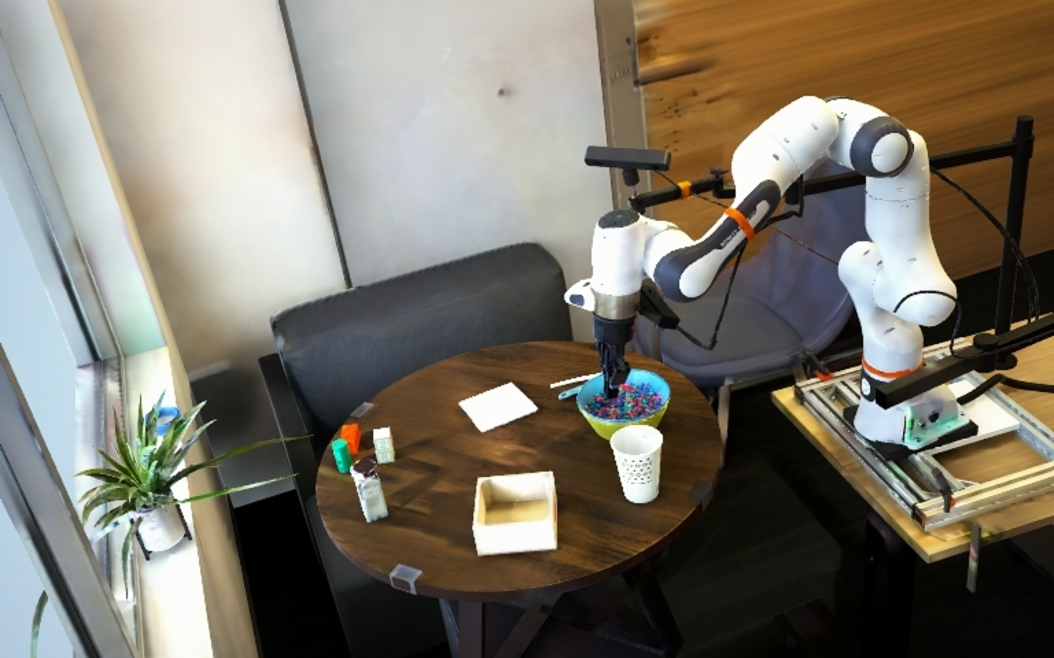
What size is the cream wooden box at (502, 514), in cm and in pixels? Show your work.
Physical span ≈ 13.9 cm
Endpoints: (473, 517), (556, 509)
Apparent span = √((556 - 473)² + (517 - 509)²) = 83 px
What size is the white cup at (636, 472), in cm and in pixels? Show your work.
Physical span ≈ 13.4 cm
Endpoints: (636, 424), (636, 503)
Apparent span = 503 - 424 = 79 px
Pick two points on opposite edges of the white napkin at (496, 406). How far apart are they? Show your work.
Physical span ≈ 12.4 cm
Endpoints: (469, 417), (525, 396)
Apparent span = √((525 - 469)² + (417 - 396)²) = 60 px
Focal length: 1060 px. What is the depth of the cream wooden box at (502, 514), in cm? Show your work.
Distance = focal length · physical span / apparent span = 1060 · 13.9 / 83 = 177.5 cm
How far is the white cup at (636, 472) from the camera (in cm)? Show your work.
Distance = focal length · physical span / apparent span = 1060 · 13.4 / 79 = 179.8 cm
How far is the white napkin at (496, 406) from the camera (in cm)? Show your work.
Distance = focal length · physical span / apparent span = 1060 · 12.4 / 60 = 219.1 cm
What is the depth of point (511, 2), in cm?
320.6
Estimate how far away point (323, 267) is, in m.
3.388
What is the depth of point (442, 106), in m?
3.276
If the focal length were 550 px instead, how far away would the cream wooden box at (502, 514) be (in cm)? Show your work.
Distance = focal length · physical span / apparent span = 550 · 13.9 / 83 = 92.1 cm
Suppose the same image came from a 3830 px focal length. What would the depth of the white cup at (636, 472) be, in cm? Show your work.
Distance = focal length · physical span / apparent span = 3830 · 13.4 / 79 = 649.6 cm
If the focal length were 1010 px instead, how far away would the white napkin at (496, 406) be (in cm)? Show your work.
Distance = focal length · physical span / apparent span = 1010 · 12.4 / 60 = 208.7 cm
